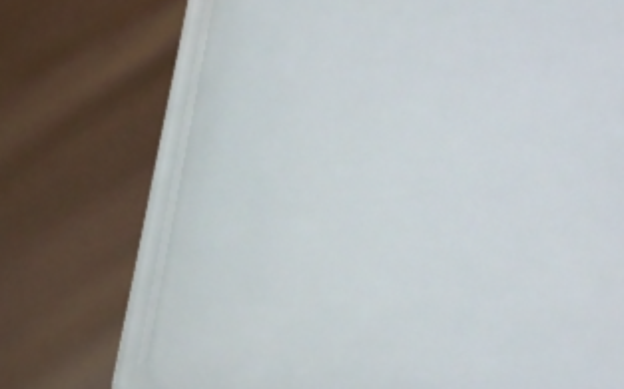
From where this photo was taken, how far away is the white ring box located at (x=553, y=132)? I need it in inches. about 3.7 inches
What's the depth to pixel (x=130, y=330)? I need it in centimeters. about 9.2 centimeters
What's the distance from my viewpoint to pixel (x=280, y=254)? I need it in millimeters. about 91 millimeters
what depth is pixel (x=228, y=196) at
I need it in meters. about 0.094 meters
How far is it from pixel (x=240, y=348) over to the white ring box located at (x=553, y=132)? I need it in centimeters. about 2.7 centimeters
